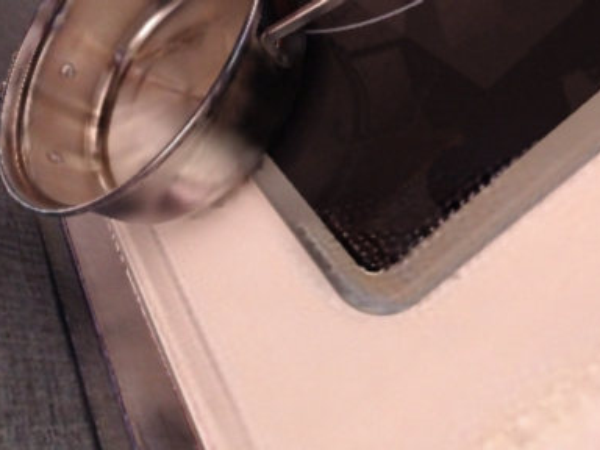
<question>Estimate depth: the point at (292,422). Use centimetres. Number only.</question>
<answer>9.5</answer>
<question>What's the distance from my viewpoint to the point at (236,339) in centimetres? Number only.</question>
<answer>10.9</answer>
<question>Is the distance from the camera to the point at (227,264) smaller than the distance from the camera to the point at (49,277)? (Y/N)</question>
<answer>Y</answer>
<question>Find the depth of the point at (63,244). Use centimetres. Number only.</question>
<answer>26.1</answer>
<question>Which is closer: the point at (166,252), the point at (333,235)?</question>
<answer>point at (333,235)</answer>
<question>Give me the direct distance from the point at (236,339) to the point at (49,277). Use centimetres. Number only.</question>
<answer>16.8</answer>
